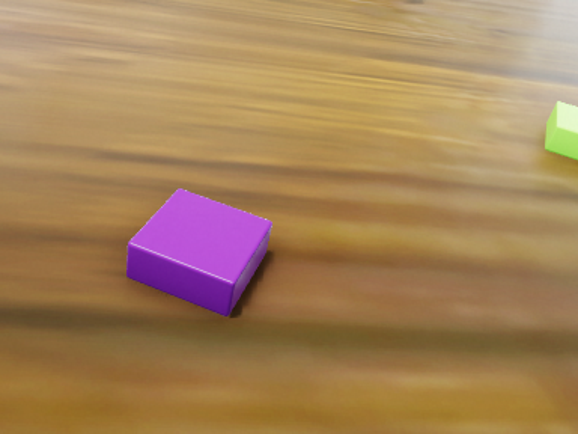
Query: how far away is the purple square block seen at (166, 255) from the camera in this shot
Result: 140 millimetres
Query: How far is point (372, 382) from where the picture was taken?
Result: 137 millimetres
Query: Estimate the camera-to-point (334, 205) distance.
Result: 190 millimetres
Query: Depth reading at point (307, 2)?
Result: 350 millimetres
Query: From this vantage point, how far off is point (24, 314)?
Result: 132 millimetres
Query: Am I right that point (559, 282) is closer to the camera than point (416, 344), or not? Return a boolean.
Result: false
